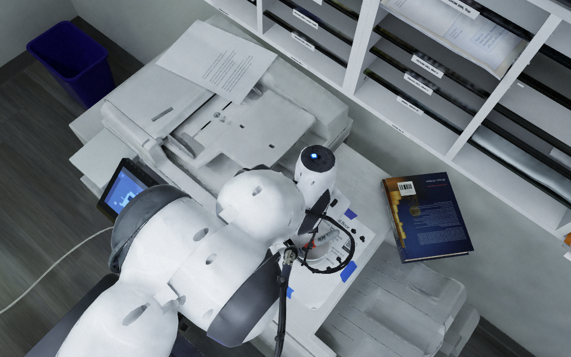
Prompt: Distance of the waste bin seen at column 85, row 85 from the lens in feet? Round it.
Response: 8

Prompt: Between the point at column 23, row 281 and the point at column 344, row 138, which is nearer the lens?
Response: point at column 344, row 138

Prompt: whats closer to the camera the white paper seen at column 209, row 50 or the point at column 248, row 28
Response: point at column 248, row 28

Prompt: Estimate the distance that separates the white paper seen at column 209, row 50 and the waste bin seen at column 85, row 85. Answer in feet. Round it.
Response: 4

